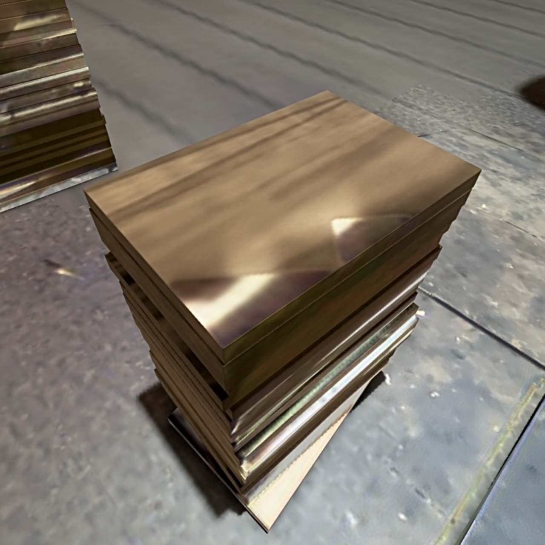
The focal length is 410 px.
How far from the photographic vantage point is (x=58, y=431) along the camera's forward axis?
13.16 inches

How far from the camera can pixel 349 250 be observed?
16.9 cm

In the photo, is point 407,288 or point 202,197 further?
point 407,288

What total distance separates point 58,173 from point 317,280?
484 millimetres

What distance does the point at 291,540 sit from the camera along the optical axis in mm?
289

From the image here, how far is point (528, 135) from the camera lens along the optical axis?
2.172 feet

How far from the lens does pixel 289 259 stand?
6.47 inches

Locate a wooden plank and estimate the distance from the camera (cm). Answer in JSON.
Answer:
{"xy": [232, 200], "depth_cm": 18.8}

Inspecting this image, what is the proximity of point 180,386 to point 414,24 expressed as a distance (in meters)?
1.079

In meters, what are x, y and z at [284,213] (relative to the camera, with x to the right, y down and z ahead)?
(0.005, -0.026, 0.183)

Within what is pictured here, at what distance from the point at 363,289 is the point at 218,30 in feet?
3.068

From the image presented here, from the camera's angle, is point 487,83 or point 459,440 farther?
point 487,83

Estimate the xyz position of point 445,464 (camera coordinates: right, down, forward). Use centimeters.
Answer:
(13.8, 15.4, 32.5)

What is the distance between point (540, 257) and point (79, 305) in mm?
521

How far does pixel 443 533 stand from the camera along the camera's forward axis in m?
0.294

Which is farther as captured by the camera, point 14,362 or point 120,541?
point 14,362

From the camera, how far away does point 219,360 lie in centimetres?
14.7

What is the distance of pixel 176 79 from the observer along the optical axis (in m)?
0.763
